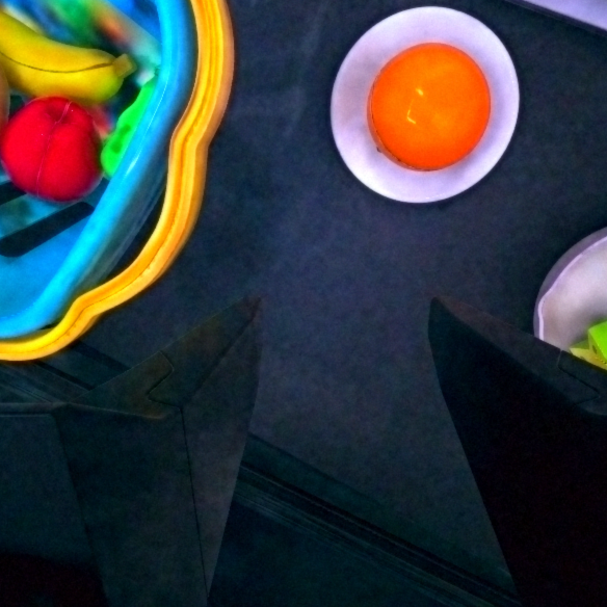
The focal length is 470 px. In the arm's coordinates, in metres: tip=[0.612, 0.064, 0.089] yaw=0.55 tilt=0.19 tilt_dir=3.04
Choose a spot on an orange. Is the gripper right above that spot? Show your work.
Orange: pixel (411, 96)
Spot straight below the gripper: (368, 201)
Offset right in the image: about 0.019 m
Offset up in the image: about 0.056 m
Image right, in the arm's axes = (cos(yaw), sin(yaw)) = (cos(0.55), sin(0.55)) = (0.853, 0.523)
Image up, in the arm's axes = (-sin(yaw), cos(yaw)) = (-0.523, 0.853)
Move = offset right * image right + offset up * image up = 0.019 * (0.853, 0.523) + 0.056 * (-0.523, 0.853) = (-0.013, 0.058) m
Goal = tip + move = (0.612, 0.064) + (-0.013, 0.058) = (0.599, 0.122) m
Distance to move = sqrt((-0.013)^2 + 0.058^2) = 0.059 m
Lined up (within 0.02 m)? 0.059 >= 0.02, so no
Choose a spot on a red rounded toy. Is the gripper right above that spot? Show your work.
Red rounded toy: pixel (66, 166)
Spot straight below the gripper: (368, 201)
Offset right in the image: about -0.160 m
Offset up in the image: about 0.022 m
Image right, in the arm's axes = (cos(yaw), sin(yaw)) = (cos(0.55), sin(0.55)) = (0.853, 0.523)
Image up, in the arm's axes = (-sin(yaw), cos(yaw)) = (-0.523, 0.853)
Move = offset right * image right + offset up * image up = -0.160 * (0.853, 0.523) + 0.022 * (-0.523, 0.853) = (-0.148, -0.065) m
Goal = tip + move = (0.612, 0.064) + (-0.148, -0.065) = (0.464, -0.001) m
Distance to move = sqrt((-0.148)^2 + (-0.065)^2) = 0.162 m
Lined up (within 0.02 m)? 0.162 >= 0.02, so no
